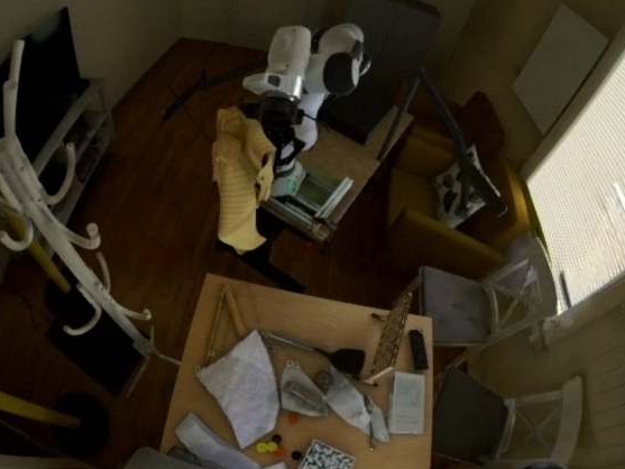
Depth to the white coat stand at (x=0, y=159), please. Answer: 1.2 ft
Looking from the camera, how much further away is the spot at (x=370, y=239) than the spot at (x=173, y=260)? Answer: 1.3 ft
Which one's further back, the yellow striped cloth at (x=238, y=215) or the chair at (x=536, y=259)? Answer: The chair
what is the distance from camera to the spot at (x=33, y=383) minus the distance to the spot at (x=297, y=73) Answer: 2.4 ft
depth from camera for the spot at (x=562, y=104) Answer: 5.0 ft
What's the 3D distance the yellow striped cloth at (x=238, y=215) to the chair at (x=536, y=259)? Answer: 4.9 ft
Is it the case that the spot at (x=40, y=364) lies farther from the camera than the spot at (x=410, y=176)? True or false? Answer: False
How far is the spot at (x=40, y=364) to the white coat stand at (x=0, y=159)? Answer: 5.8 ft
